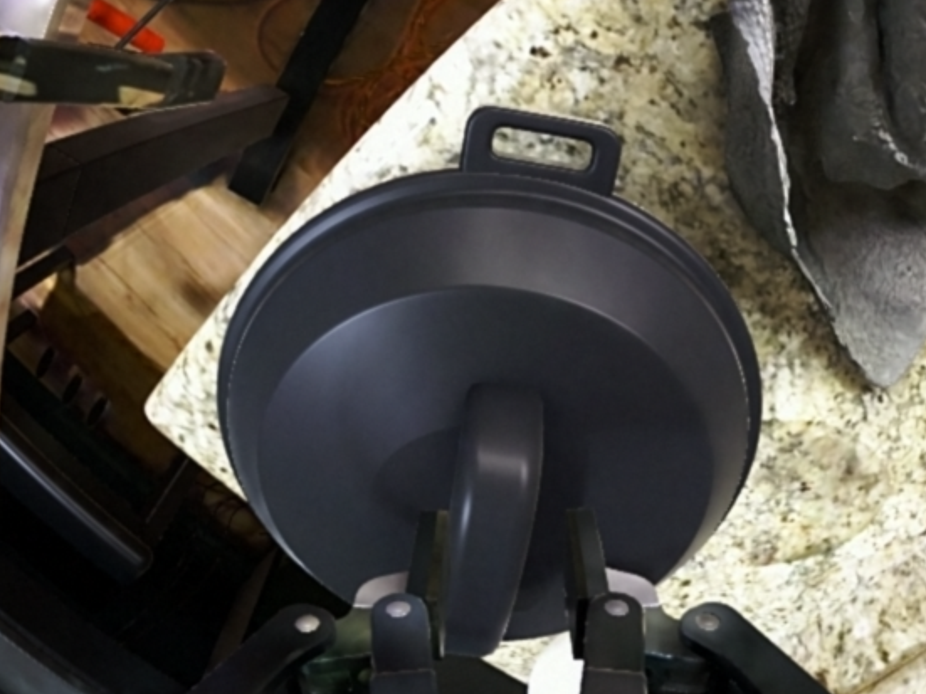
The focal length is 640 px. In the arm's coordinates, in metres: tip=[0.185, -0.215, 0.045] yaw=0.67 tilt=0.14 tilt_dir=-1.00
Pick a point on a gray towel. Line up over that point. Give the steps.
Gray towel: pixel (849, 15)
Going straight down, the gripper lands at: (508, 409)
Offset right in the picture ≈ 0.125 m
Offset up in the picture ≈ 0.148 m
Picture right, in the arm's axes = (cos(yaw), sin(yaw)) = (cos(0.67), sin(0.67)) = (0.784, 0.621)
Picture up, in the arm's axes = (-sin(yaw), cos(yaw)) = (-0.621, 0.784)
Move = offset right * picture right + offset up * picture up = 0.125 * (0.784, 0.621) + 0.148 * (-0.621, 0.784) = (0.006, 0.194) m
New position = tip + move = (0.185, -0.215) + (0.006, 0.194) = (0.191, -0.021) m
Length of the move = sqrt(0.006^2 + 0.194^2) = 0.194 m
Lined up to begin with (within 0.02 m)? 0.194 >= 0.02, so no
